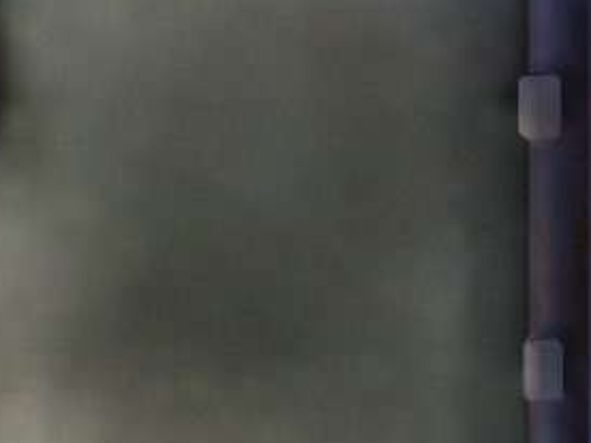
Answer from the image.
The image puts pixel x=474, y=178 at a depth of 5 inches.
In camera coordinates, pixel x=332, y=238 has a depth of 5 inches.
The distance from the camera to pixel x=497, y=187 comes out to 5 inches.
